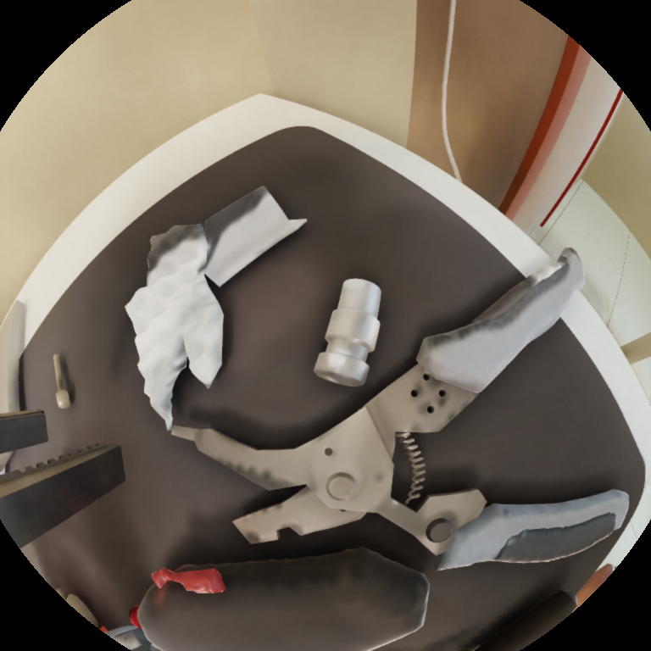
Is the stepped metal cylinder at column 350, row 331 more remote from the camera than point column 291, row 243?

No.

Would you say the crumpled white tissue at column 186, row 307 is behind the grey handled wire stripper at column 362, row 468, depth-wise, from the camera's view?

Yes.

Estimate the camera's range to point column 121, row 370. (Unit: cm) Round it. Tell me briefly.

Roughly 10 centimetres.

